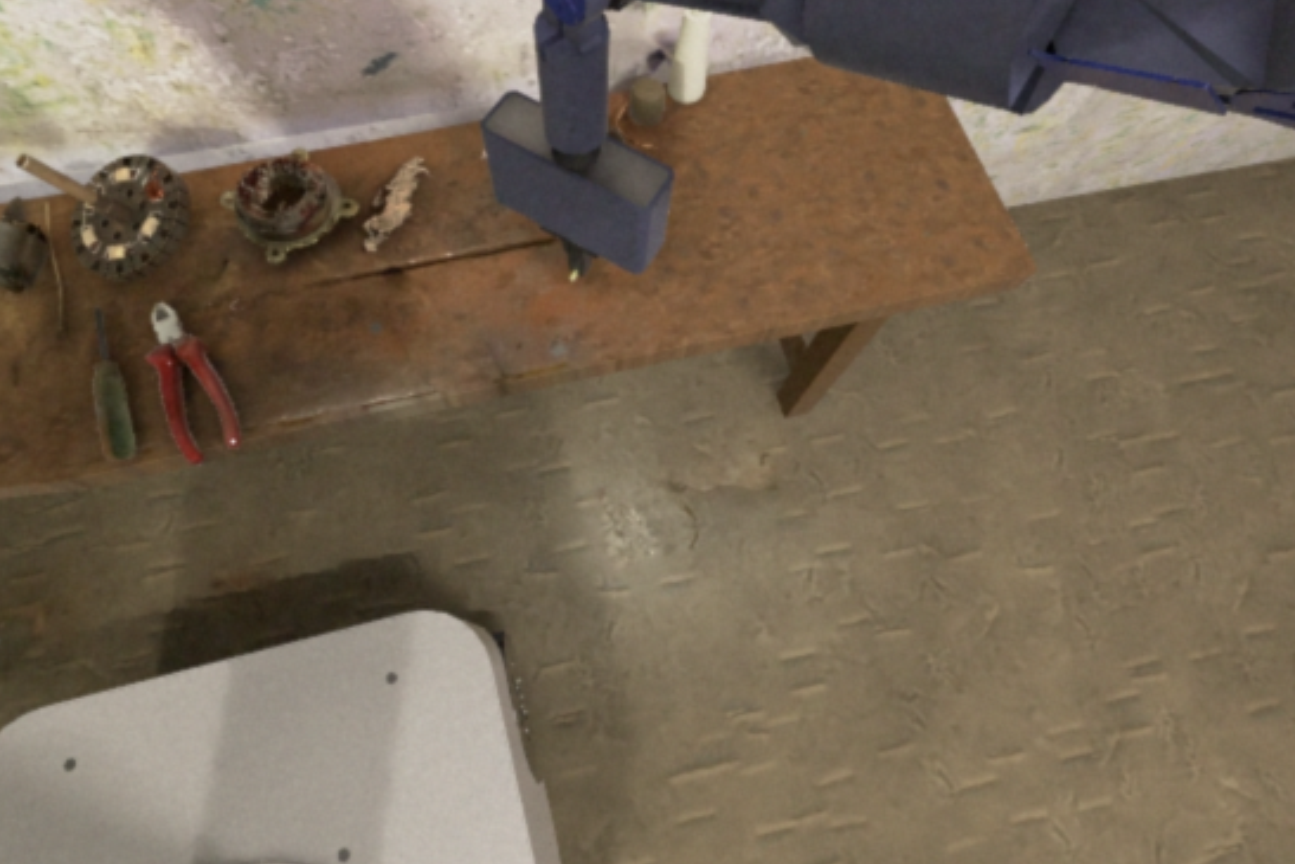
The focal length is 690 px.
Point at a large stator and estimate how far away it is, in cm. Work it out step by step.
Position in the image: (249, 214)
Endpoints: (246, 235), (326, 171)
Span in the image = sqrt((326 - 246)^2 + (235 - 171)^2) = 102 px
Physical span: about 10.7 cm
Distance = focal length * physical span / span in the image = 690 * 10.7 / 102 = 72.4 cm
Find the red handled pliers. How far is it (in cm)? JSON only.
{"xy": [190, 346], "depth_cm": 65.6}
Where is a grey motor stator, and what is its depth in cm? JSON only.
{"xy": [157, 214], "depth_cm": 68.5}
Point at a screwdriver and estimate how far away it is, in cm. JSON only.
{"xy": [102, 389], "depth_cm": 64.1}
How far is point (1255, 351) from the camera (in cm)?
124.6
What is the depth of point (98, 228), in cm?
69.6
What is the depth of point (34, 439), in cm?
65.0
